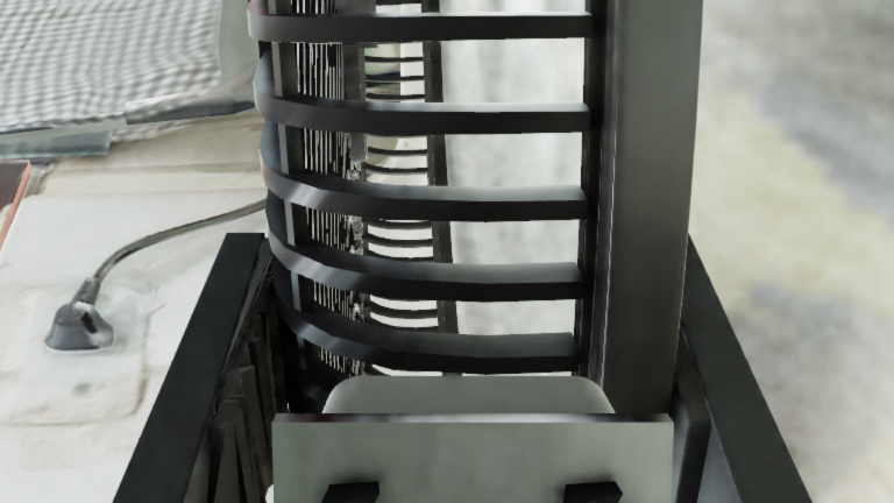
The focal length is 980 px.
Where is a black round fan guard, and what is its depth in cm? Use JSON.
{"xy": [630, 278], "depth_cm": 12.4}
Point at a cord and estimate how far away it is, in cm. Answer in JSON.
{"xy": [227, 218], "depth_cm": 69.2}
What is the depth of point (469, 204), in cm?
12.5
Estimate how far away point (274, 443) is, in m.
0.066
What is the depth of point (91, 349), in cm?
59.9
